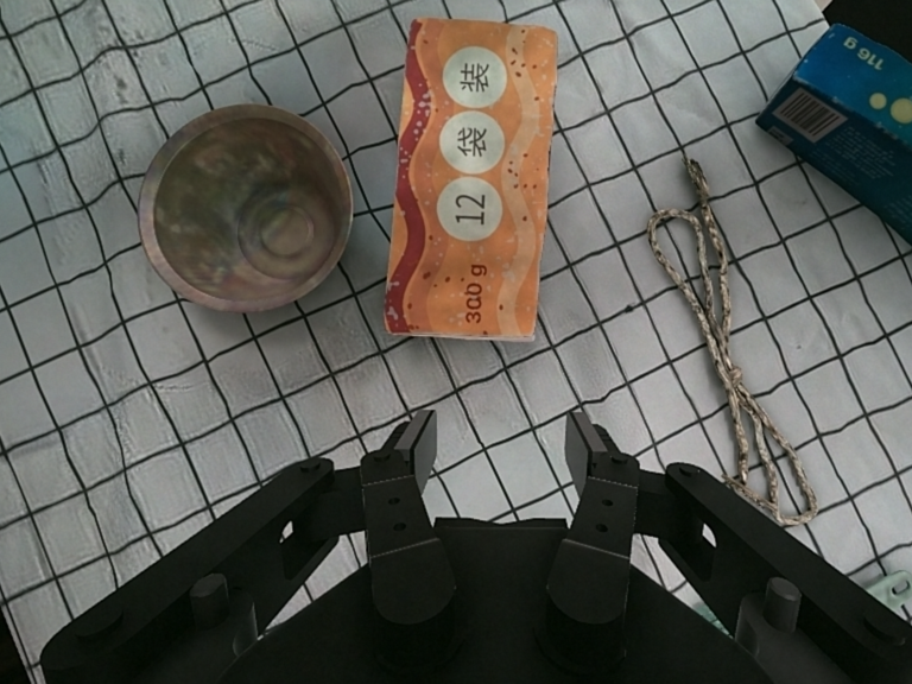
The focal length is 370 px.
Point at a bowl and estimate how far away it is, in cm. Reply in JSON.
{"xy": [255, 215], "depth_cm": 27.2}
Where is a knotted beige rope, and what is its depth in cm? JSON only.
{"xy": [732, 381], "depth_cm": 26.1}
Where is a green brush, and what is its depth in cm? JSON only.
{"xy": [888, 583], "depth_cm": 25.6}
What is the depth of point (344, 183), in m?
0.233
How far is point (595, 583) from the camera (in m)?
0.058
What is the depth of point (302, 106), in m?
0.278
